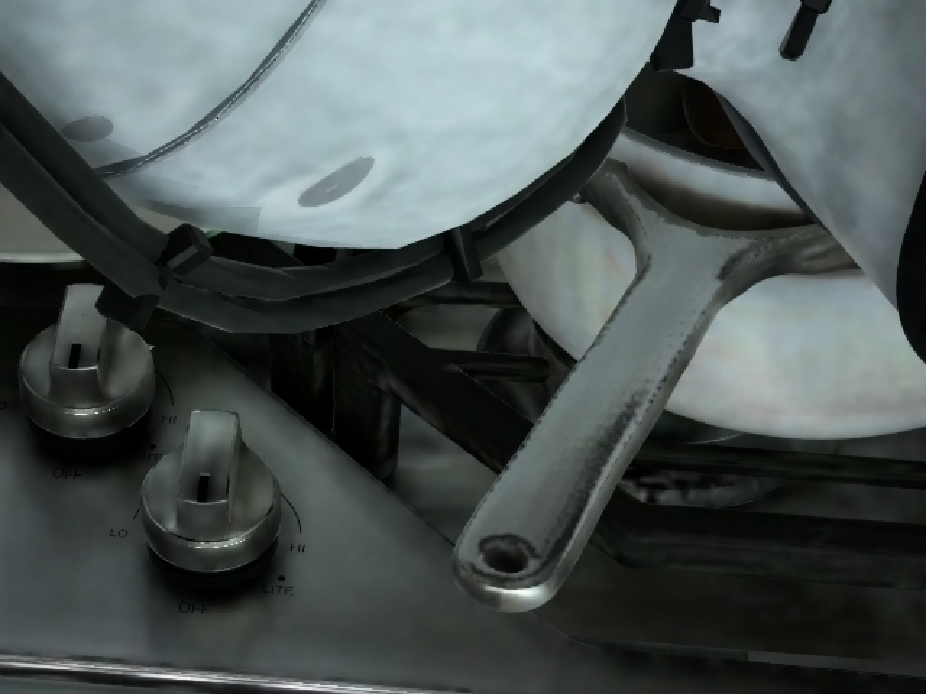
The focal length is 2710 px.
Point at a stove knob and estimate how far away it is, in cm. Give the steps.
Location: (83, 365)
Opposite edges: (37, 334), (148, 407)
Span in pixels = sqrt((148 - 37)^2 + (407 - 334)^2) = 133 px
Actual span: about 4.3 cm
Depth = focal length * actual span / span in pixels = 2710 * 4.3 / 133 = 87.6 cm
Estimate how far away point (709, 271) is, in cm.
71.0
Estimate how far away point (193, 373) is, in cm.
87.7
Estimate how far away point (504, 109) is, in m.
0.369
